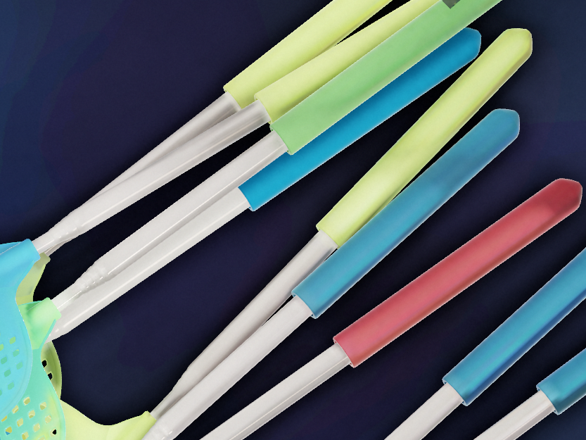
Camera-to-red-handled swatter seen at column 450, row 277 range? Approximately 87.6cm.
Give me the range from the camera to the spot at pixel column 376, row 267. Approximately 89.1cm.
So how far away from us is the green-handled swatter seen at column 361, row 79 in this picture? Approximately 87.5cm.
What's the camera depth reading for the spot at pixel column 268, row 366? Approximately 88.6cm.
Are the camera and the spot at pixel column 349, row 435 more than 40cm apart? Yes.
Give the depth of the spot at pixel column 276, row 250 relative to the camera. Approximately 89.1cm.
